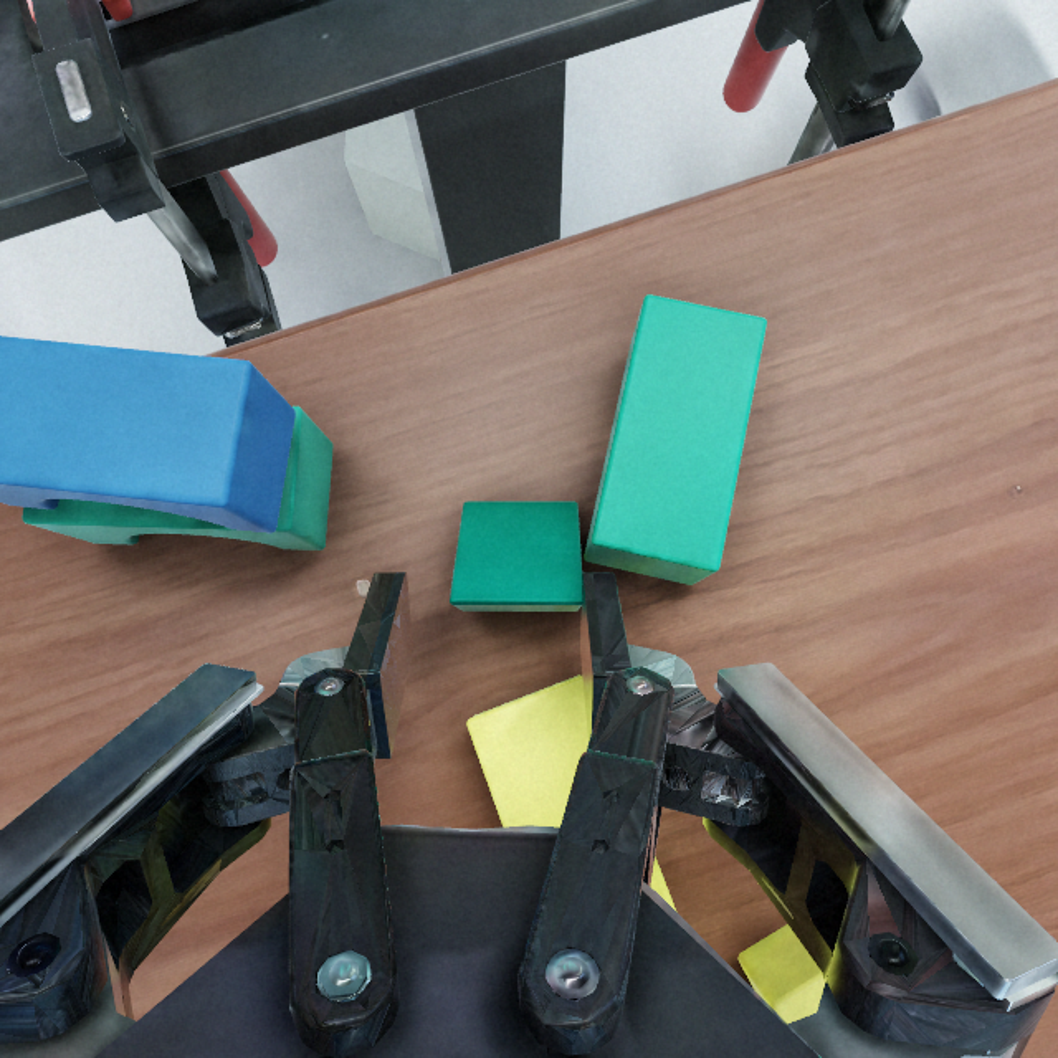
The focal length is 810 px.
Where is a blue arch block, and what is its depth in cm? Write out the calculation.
Pixel: (238, 453)
Edge pixels: (134, 507), (150, 350)
Size in pixels = sqrt((150 - 134)^2 + (507 - 350)^2) = 158 px
Real size ≈ 3.0 cm
Distance from the camera = focal length * real size / size in pixels = 810 * 3.0 / 158 = 15.4 cm
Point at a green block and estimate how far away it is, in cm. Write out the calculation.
Pixel: (538, 536)
Edge pixels: (456, 556), (581, 556)
Size in pixels = 581 - 456 = 125 px
Real size ≈ 2.9 cm
Distance from the camera = focal length * real size / size in pixels = 810 * 2.9 / 125 = 18.8 cm
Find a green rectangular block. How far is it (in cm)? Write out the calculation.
Pixel: (688, 465)
Edge pixels: (648, 575), (707, 305)
Size in pixels = sqrt((707 - 648)^2 + (575 - 305)^2) = 276 px
Real size ≈ 6.3 cm
Distance from the camera = focal length * real size / size in pixels = 810 * 6.3 / 276 = 18.5 cm
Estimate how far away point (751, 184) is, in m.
0.22
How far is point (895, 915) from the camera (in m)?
0.10
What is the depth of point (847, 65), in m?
0.31
